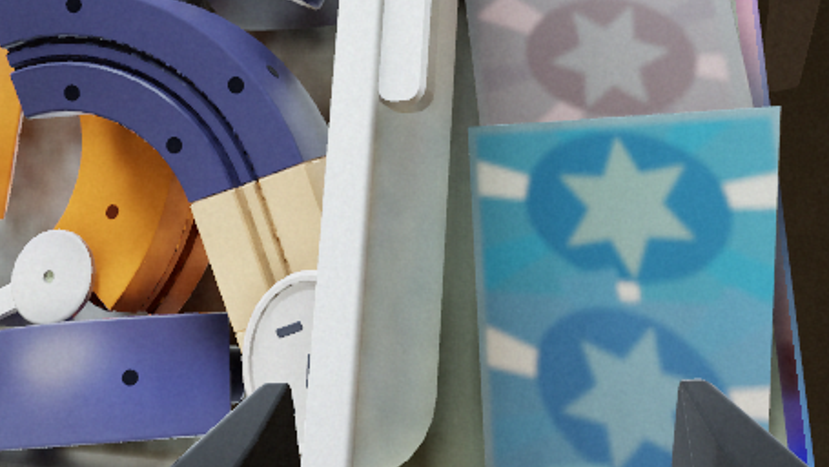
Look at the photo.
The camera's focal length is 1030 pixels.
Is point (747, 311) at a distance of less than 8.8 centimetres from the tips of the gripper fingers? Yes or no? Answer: No
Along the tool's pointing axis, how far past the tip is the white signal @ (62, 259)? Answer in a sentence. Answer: In the pointing direction, the distance still to close between the jaws and the white signal @ (62, 259) is 16.0 centimetres.
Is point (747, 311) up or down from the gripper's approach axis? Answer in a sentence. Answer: In the end effector's frame, pointing straight at point (747, 311) requires the gripper to move down.
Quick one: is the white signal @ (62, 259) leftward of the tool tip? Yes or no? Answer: Yes
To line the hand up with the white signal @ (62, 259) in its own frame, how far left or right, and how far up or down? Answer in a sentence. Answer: The in-plane displacement from the gripper axis to the white signal @ (62, 259) amounts to 11.9 centimetres left and 8.7 centimetres down.
